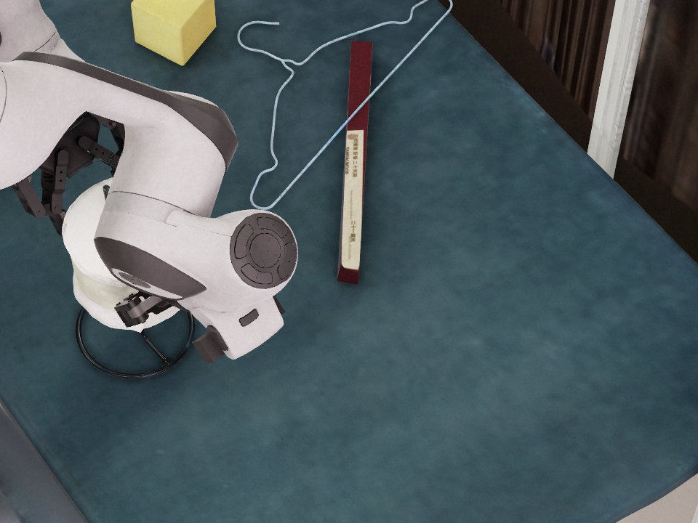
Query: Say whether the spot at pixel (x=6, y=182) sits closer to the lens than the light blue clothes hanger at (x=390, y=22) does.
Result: yes
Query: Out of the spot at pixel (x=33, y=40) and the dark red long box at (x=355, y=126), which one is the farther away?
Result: the dark red long box at (x=355, y=126)
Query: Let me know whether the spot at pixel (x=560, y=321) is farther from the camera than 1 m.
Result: yes
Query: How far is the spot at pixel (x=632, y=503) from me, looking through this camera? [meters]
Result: about 2.3 m
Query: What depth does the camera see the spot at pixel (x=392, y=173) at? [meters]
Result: about 2.6 m
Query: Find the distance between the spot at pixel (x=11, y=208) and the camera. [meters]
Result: about 2.5 m
